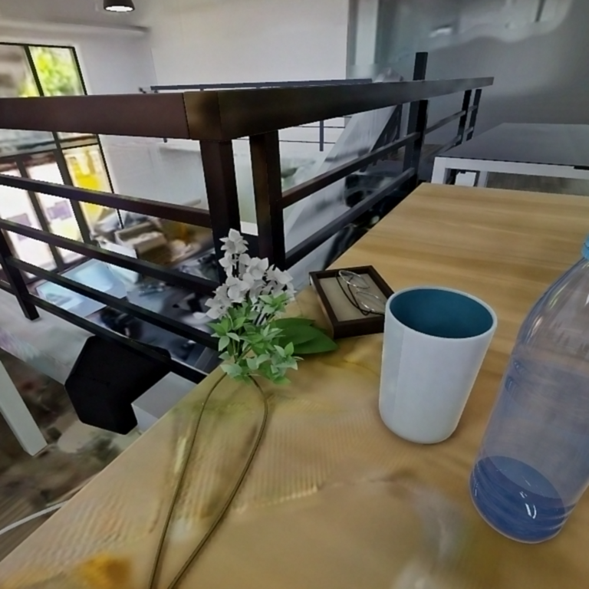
Q: How far back from the lens is the thin rimmed eyeglasses? Report lengths in m. Round it.
A: The thin rimmed eyeglasses lie at roughly 0.47 m from the camera.
Q: I'm curious how long the tumbler is. Report lengths in m. Round it.
A: The longest measurement of the tumbler is around 0.13 m.
Q: From the camera, how far is the tumbler? Report lengths in m. Round it.
A: The camera depth at the tumbler is 0.28 m.
